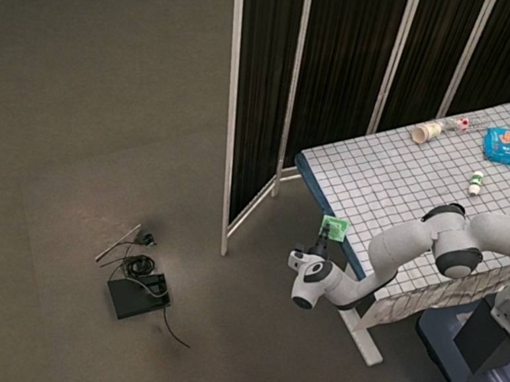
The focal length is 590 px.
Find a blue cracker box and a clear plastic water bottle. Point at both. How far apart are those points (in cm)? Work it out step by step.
Blue cracker box: pixel (501, 140), depth ≈ 234.0 cm
Clear plastic water bottle: pixel (484, 120), depth ≈ 240.7 cm
Gap across the image ≈ 9.6 cm
Depth gap = 240.7 - 234.0 = 6.7 cm
Distance = √(gap across the image² + depth gap²) = √(9.6² + 6.7²) = 11.7 cm
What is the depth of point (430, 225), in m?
1.655
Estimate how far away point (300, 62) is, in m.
2.511
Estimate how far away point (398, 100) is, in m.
2.924
